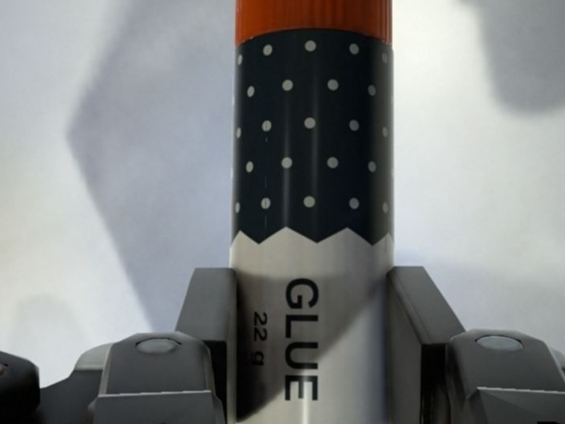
What's the camera depth reading for the spot at pixel x=97, y=81? (Unit: m) Tell me briefly. I'd estimate 0.303 meters.
What distance is the spot at pixel x=197, y=268 from the camera at? (Unit: m) Tell me briefly. That's 0.142 meters.
I wonder if the glue stick at x=309, y=240 is further away from the camera than the spot at pixel x=193, y=207. nope
